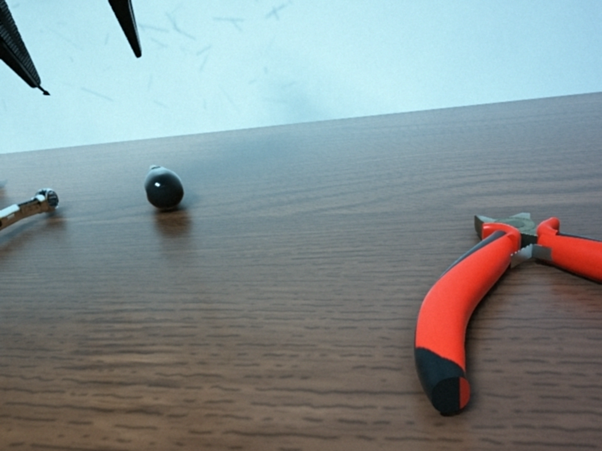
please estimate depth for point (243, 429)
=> 0.101m
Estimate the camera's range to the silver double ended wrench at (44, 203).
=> 0.303m
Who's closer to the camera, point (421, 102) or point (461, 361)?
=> point (461, 361)
